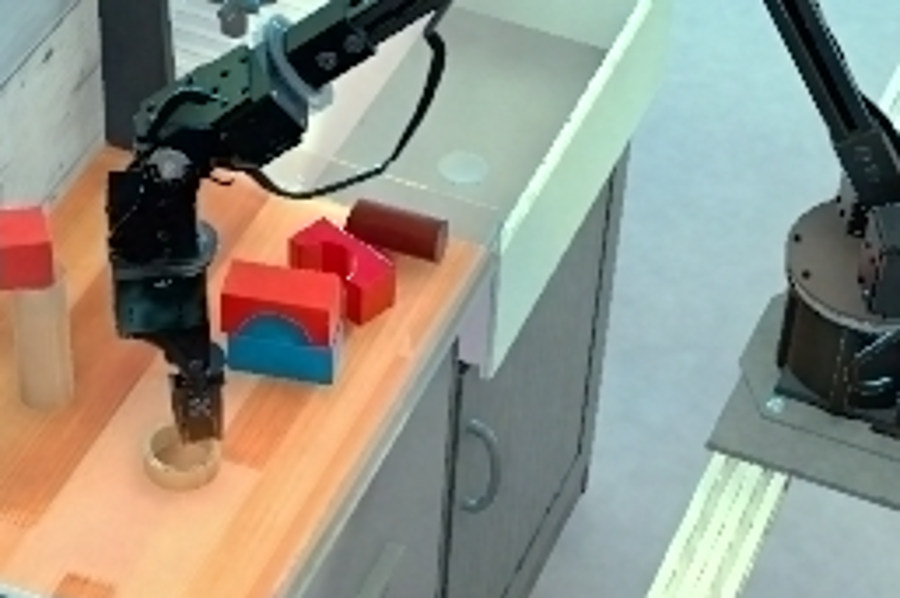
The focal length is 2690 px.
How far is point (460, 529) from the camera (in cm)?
179.4
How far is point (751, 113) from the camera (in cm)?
257.8
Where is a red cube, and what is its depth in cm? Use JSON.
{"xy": [22, 257], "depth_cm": 138.4}
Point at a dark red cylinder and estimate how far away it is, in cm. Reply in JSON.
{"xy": [404, 236], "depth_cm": 155.7}
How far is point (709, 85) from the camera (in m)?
2.603
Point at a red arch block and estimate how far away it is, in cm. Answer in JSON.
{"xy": [306, 253], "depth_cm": 153.5}
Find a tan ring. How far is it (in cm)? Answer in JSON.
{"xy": [176, 480], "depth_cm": 142.3}
